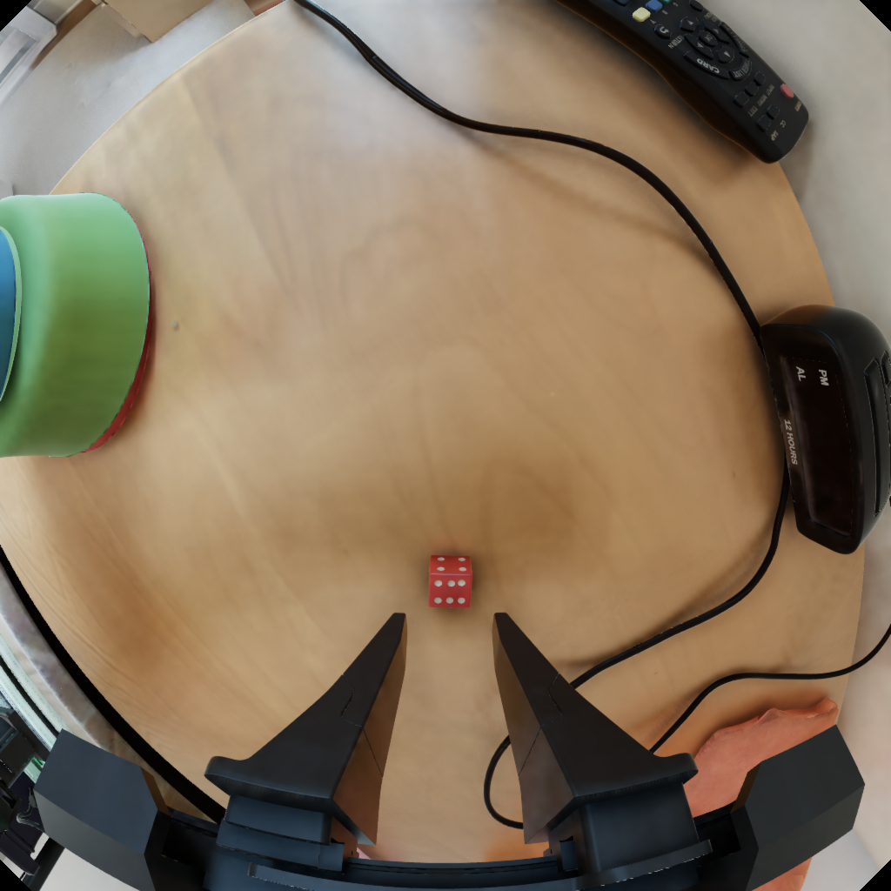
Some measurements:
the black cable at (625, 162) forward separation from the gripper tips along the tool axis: 3.8 centimeters
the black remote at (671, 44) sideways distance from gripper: right by 7.9 centimeters
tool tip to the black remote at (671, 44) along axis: 5.1 centimeters
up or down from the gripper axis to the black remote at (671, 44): up
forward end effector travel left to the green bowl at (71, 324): 1.2 centimeters
